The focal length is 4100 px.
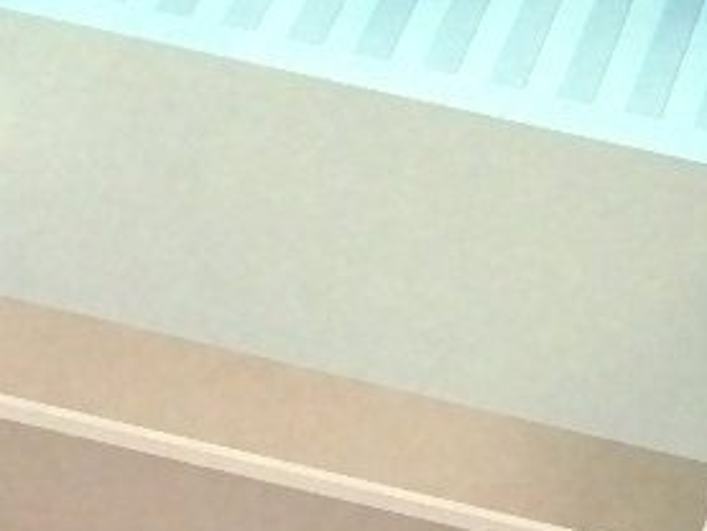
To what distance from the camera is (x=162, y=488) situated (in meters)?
0.94

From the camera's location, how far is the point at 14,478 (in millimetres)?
945

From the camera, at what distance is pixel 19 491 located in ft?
3.10

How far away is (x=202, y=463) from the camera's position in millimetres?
929
